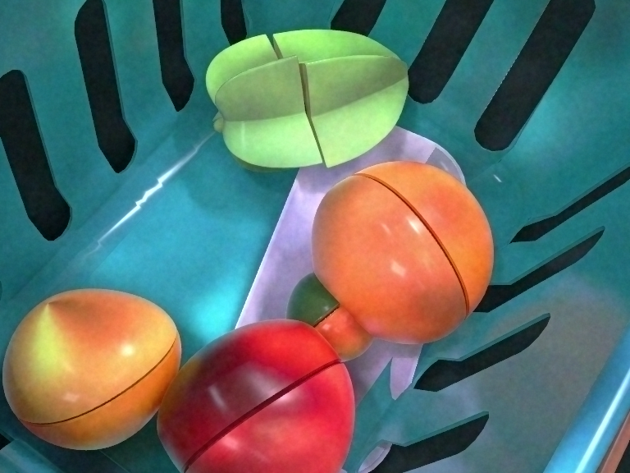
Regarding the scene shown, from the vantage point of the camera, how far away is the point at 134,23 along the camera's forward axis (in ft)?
0.972

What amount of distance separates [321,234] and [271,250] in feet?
0.112

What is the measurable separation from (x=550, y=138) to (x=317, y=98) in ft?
0.276

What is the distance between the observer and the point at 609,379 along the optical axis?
0.642ft

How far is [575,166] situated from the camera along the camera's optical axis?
337 millimetres

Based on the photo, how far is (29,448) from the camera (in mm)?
286

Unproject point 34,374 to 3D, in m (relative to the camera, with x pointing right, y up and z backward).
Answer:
(-0.074, -0.036, -0.264)

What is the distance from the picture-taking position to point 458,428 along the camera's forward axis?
32.5cm

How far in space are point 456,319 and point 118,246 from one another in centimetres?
11.3

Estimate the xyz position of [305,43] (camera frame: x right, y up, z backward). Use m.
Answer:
(-0.003, 0.065, -0.338)

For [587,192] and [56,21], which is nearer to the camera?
[56,21]

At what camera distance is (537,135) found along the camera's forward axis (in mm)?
350

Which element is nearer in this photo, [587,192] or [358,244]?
[358,244]

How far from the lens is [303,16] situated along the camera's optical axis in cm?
36.8

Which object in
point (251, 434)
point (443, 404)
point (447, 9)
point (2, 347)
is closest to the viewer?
point (251, 434)

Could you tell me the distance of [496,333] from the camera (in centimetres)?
28.9
